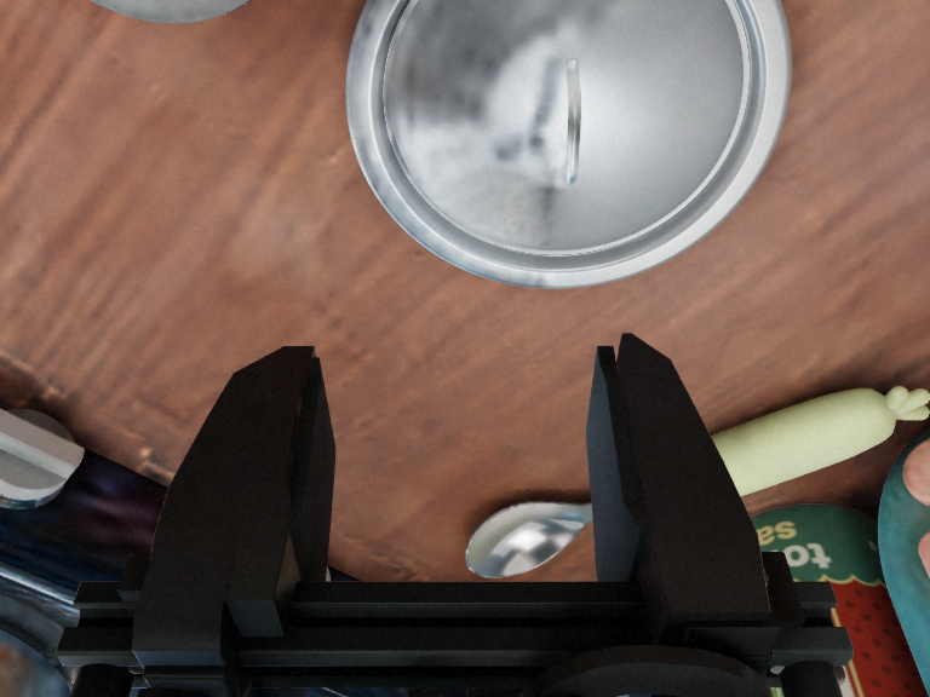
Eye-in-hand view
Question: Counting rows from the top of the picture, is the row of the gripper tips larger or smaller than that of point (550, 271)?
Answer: Larger

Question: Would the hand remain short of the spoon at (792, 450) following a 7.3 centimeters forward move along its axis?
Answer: No

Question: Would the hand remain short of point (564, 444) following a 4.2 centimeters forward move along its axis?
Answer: Yes

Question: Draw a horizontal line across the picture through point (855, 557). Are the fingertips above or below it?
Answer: Above

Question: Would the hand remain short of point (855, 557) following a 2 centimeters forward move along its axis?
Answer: Yes

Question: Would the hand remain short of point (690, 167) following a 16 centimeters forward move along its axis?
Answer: No

